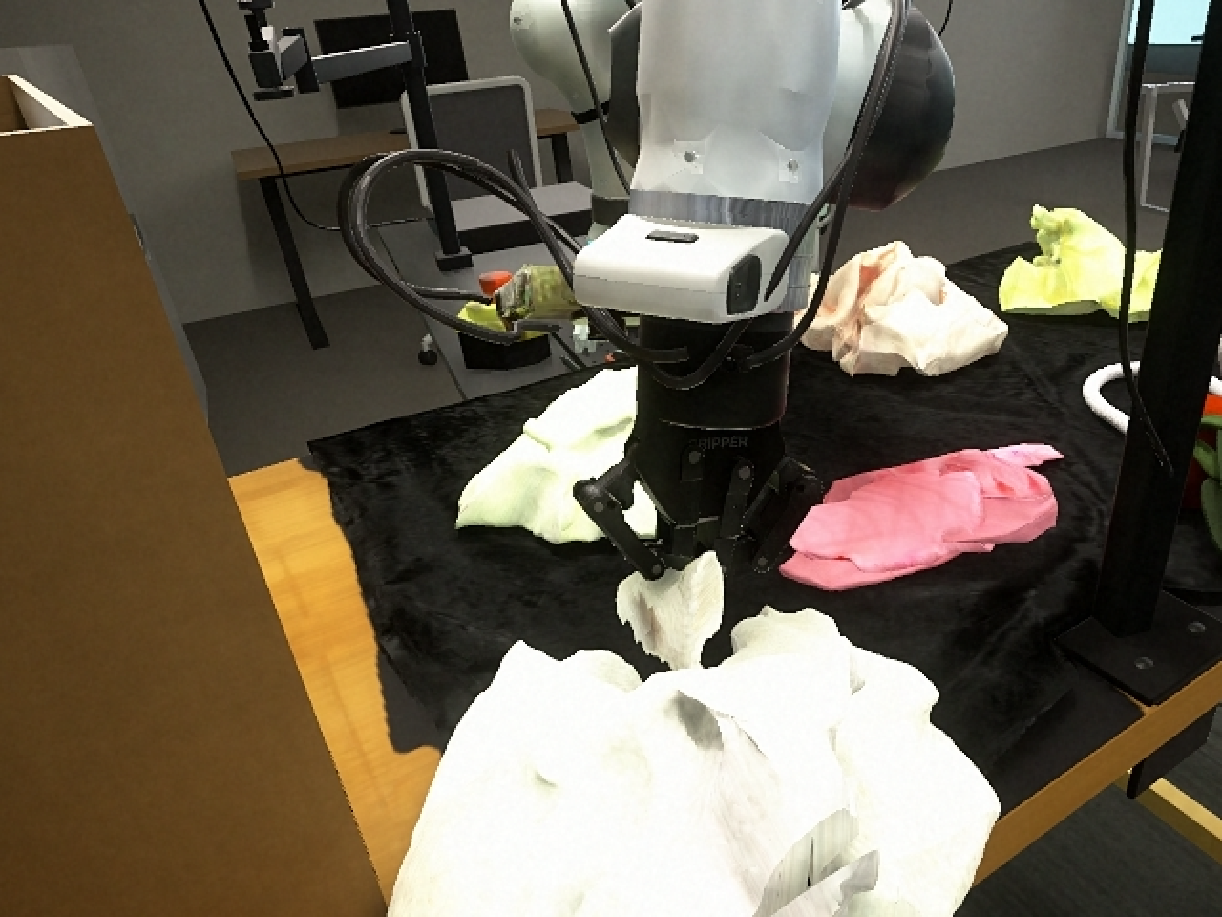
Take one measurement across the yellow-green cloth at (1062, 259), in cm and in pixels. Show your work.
Physical size: about 11.3 cm
Endpoints: (1057, 314), (1068, 208)
Size in pixels = sqrt((1068 - 1057)^2 + (314 - 208)^2) = 107 px
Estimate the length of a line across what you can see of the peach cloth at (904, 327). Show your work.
Physical size: about 12.7 cm
Endpoints: (875, 374), (944, 265)
Size in pixels = sqrt((944 - 875)^2 + (374 - 265)^2) = 129 px
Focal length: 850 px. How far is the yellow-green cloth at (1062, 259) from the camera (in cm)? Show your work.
Distance from the camera = focal length * physical size / size in pixels = 850 * 11.3 / 107 = 89.8 cm
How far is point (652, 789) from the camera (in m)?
0.324
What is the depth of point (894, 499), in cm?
57.2
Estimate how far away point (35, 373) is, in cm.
21.1
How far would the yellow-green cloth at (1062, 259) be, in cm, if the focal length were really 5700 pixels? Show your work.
Distance from the camera = focal length * physical size / size in pixels = 5700 * 11.3 / 107 = 602.0 cm
